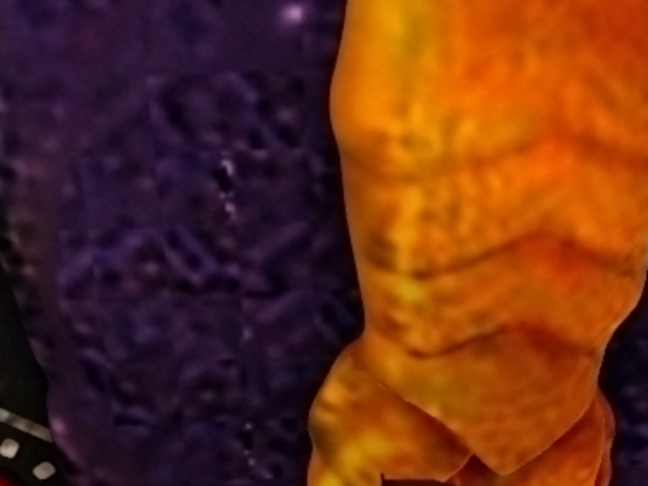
| camera-to-orange-yellow toy at (529,26) distance | 90 millimeters. |
| viewer distance to the spot at pixel (520,121) | 90 millimeters. |
| camera depth of the spot at pixel (265,191) | 110 millimeters. |
| lens-to-spot at pixel (235,75) distance | 106 millimeters. |
